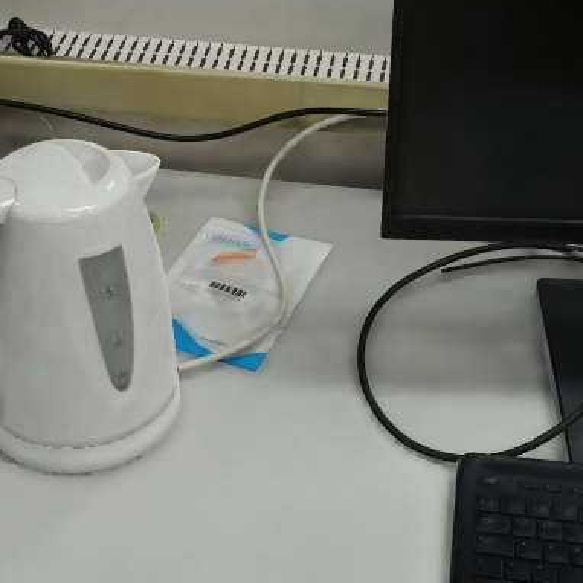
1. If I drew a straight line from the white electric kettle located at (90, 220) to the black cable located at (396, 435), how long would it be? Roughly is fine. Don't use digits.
twelve inches
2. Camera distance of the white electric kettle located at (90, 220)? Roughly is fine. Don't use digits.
thirty-four inches
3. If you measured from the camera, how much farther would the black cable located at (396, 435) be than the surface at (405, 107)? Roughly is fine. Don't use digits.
six inches
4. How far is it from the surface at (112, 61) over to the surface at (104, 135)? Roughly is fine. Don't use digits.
six inches
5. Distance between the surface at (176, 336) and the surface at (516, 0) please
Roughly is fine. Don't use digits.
eighteen inches
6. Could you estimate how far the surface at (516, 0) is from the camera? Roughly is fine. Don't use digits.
thirty-one inches
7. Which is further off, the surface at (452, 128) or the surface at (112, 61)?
the surface at (112, 61)
